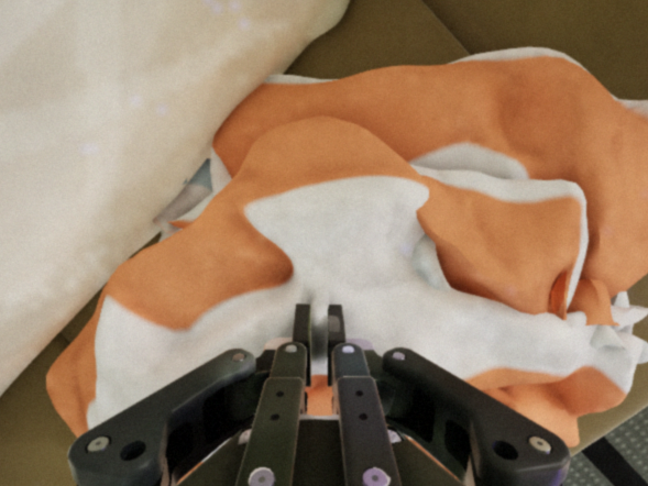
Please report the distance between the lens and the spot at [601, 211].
8.1in
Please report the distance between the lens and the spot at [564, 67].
8.7in
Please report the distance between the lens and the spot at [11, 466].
18.0in
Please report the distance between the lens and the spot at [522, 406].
8.7in
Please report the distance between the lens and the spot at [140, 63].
6.1in
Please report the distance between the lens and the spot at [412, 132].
9.2in
